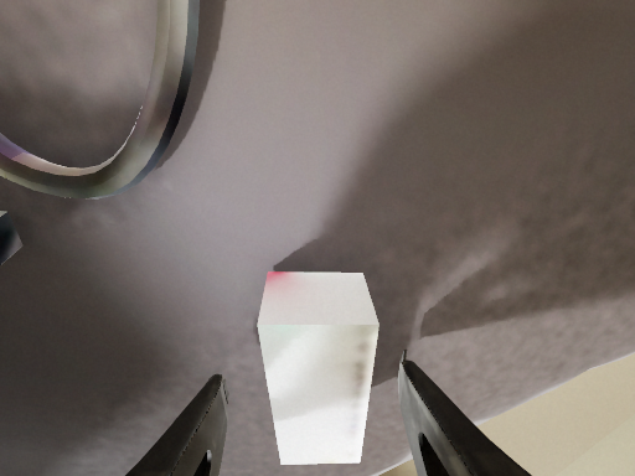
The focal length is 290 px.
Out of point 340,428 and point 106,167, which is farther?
point 340,428

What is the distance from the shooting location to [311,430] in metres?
0.09

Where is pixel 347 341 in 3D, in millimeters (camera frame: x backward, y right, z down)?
(-74, 8, 27)

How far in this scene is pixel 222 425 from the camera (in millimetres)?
88

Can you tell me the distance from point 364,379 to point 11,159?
104mm

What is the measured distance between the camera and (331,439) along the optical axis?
0.10 meters

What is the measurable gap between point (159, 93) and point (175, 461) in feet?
0.26

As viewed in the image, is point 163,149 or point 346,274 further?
point 346,274

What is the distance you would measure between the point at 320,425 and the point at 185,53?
0.11 m

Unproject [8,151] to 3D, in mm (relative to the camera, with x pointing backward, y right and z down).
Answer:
(-66, -72, -20)

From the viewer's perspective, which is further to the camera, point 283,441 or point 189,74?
point 283,441

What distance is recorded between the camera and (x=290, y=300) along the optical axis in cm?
7.9

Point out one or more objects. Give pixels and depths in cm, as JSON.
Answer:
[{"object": "white rectangular block", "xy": [310, 403], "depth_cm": 8.6}, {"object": "grey ring", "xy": [171, 68], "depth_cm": 5.9}]

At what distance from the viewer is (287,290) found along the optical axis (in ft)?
0.27

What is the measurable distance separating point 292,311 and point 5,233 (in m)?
0.08

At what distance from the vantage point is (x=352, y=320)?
7.3 centimetres

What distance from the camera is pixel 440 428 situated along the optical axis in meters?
0.07

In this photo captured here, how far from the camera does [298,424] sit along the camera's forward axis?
0.09 meters
